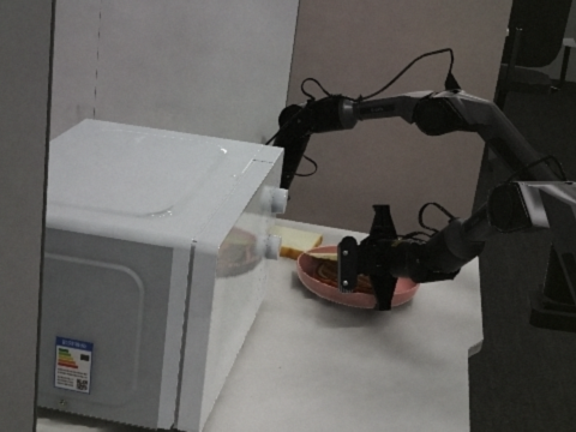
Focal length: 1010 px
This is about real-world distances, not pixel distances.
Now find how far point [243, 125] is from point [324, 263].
0.38 m.

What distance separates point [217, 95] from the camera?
1.95 m.

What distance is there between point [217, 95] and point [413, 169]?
0.89 m.

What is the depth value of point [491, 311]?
3.59 m.

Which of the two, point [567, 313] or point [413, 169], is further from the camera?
Point [413, 169].

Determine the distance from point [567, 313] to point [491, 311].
2.00 m.

